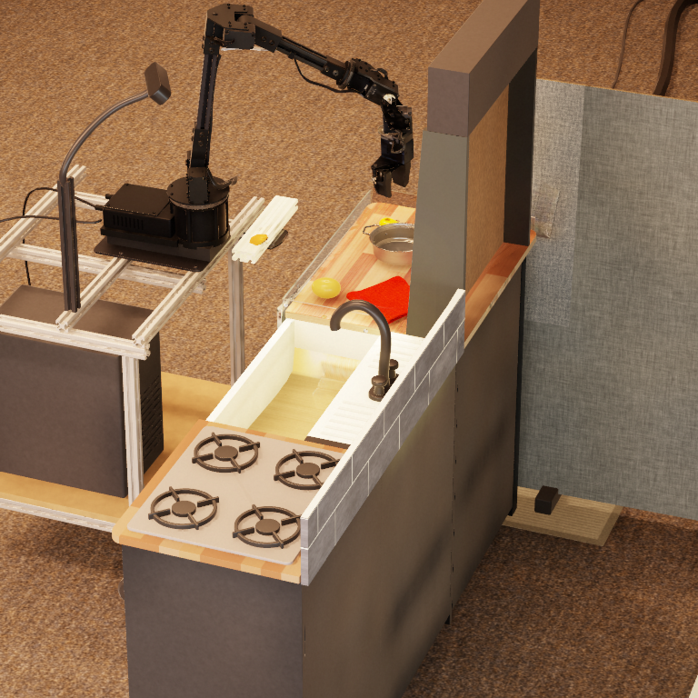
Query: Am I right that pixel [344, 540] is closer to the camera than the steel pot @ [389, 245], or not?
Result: yes
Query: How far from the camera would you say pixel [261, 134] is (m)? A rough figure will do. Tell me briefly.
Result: I'd estimate 5.9 metres.
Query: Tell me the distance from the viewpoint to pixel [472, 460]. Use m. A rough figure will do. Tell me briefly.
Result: About 4.4 metres from the camera.
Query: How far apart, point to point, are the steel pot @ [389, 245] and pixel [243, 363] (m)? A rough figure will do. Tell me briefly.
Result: That's roughly 0.4 metres.
